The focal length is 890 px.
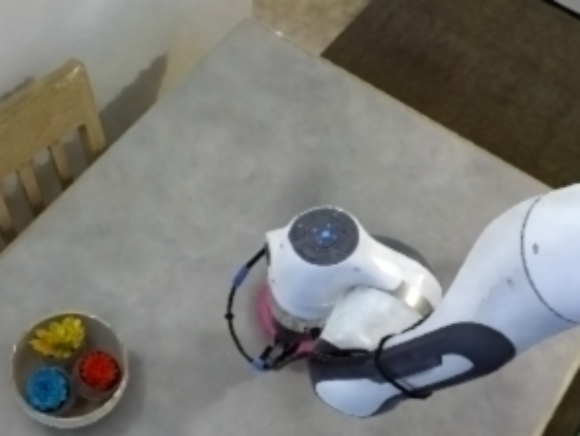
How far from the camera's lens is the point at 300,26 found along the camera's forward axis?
2652 mm

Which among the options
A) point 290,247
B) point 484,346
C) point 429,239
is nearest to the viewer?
point 484,346

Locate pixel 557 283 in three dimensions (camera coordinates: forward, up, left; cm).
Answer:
(69.6, -4.9, -19.9)

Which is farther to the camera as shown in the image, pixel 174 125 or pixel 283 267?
pixel 174 125

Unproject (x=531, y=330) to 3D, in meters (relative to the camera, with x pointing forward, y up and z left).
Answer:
(0.748, -0.092, -0.194)

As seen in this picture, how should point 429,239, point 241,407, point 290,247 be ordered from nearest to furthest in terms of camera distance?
1. point 290,247
2. point 241,407
3. point 429,239

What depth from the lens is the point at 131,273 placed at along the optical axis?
1.273 metres

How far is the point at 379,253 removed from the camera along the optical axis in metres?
0.921

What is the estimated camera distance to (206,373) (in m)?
1.207

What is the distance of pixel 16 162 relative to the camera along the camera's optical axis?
50.33 inches

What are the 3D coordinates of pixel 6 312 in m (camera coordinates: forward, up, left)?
(1.209, -0.132, 0.394)

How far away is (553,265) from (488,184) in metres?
0.778

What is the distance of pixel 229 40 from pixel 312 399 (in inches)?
25.98

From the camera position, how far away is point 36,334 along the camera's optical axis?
1.145m

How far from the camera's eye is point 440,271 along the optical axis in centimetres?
135.6

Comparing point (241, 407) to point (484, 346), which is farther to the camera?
point (241, 407)

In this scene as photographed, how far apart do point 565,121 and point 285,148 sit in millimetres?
1396

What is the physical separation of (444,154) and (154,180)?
471 millimetres

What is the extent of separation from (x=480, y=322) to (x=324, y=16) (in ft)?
6.731

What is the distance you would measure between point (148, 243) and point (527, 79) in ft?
5.491

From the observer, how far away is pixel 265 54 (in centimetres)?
154.2

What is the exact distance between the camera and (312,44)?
2620mm

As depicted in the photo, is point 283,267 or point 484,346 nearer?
point 484,346
